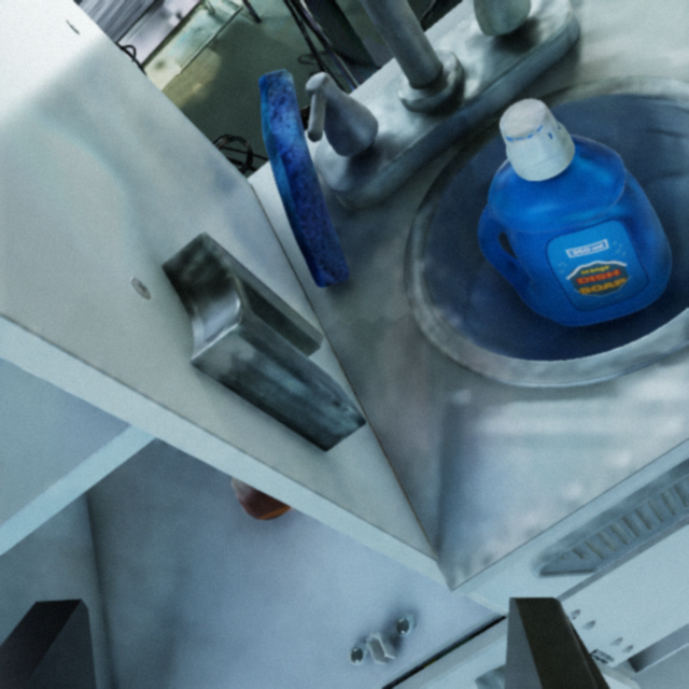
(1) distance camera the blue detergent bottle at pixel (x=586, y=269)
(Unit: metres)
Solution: 0.323 m
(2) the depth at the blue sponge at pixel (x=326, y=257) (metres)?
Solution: 0.356 m
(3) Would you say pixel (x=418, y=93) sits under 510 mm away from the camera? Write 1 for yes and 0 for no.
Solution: 1
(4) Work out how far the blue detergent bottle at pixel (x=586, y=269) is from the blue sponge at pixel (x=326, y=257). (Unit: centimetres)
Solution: 12.2 cm
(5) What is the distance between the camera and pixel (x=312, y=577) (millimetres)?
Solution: 411 mm
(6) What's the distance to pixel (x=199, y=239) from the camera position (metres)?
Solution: 0.222 m
